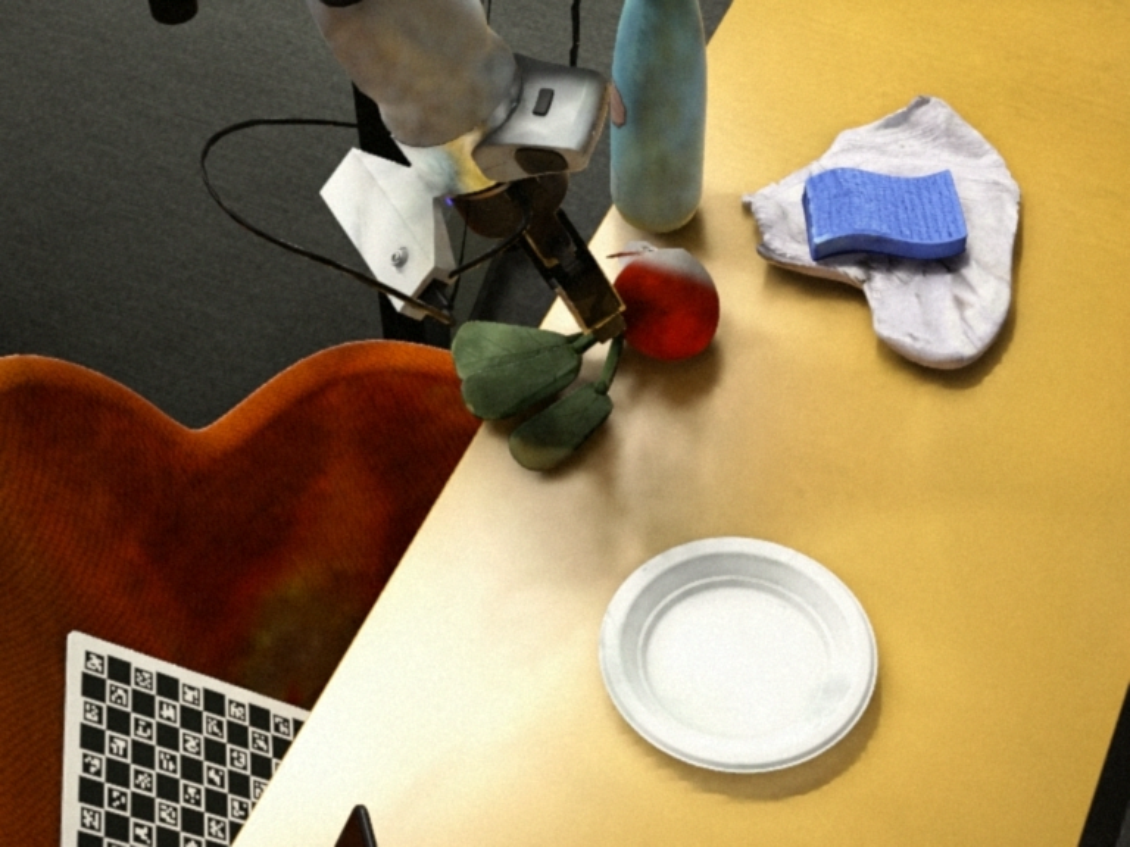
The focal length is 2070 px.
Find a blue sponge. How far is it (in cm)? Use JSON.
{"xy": [910, 205], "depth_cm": 148.3}
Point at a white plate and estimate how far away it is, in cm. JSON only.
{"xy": [792, 638], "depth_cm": 130.4}
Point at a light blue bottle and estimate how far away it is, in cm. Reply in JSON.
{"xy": [662, 100], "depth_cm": 142.1}
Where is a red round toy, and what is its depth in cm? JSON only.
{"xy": [670, 290], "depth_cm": 140.5}
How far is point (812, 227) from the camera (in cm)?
147.1
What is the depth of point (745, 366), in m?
1.448
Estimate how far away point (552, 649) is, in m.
1.304
